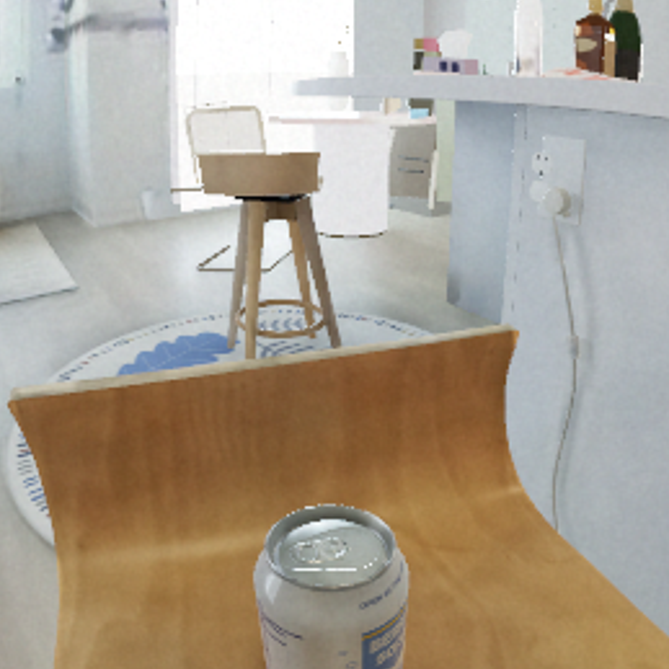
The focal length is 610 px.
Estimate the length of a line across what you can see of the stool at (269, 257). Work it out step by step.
Actual size ≈ 56.4 cm
Endpoints: (257, 152), (279, 338)
Apparent size = √((279 - 257)² + (338 - 152)²) = 187 px
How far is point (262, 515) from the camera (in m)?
0.383
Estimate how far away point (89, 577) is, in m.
0.323
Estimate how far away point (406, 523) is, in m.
0.404
